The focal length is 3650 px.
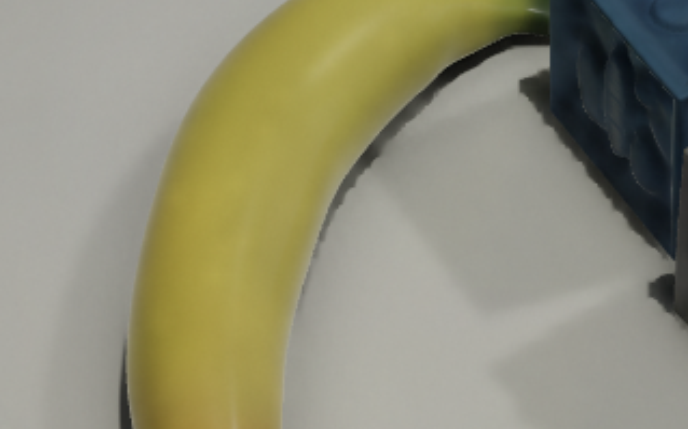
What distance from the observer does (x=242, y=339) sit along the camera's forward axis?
2.489ft

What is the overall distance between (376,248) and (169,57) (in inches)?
3.04

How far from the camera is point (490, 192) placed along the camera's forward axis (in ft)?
2.705

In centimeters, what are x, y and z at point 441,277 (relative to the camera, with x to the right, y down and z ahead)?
(2.1, 1.4, 80.9)

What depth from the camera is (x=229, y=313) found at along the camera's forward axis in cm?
76.1

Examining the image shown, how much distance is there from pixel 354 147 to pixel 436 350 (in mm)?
50

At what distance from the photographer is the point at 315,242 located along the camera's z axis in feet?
2.614

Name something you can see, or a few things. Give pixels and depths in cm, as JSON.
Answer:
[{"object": "toy banana", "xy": [320, 93], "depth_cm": 80.1}]

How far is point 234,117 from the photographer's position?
31.12 inches

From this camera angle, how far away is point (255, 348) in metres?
0.760

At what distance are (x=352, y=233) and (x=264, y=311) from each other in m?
0.057

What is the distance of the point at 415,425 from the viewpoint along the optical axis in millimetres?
783

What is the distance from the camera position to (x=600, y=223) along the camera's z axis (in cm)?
81.7

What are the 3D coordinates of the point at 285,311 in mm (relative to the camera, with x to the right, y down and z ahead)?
(-12, 21, 775)
